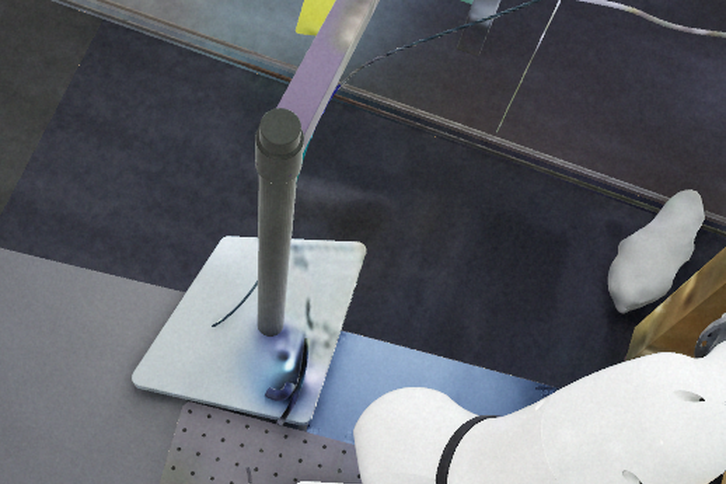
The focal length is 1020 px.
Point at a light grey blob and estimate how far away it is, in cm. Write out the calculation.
Location: (645, 274)
Edges: (629, 235), (678, 267)
Apparent size = sqrt((678 - 629)**2 + (267 - 235)**2) = 59 px
Actual size ~ 12.1 cm
Distance from the camera = focal length * actual size / apparent size = 1020 * 12.1 / 59 = 209.2 cm
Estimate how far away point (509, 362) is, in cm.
212.7
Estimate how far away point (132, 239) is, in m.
2.18
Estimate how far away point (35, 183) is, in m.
2.22
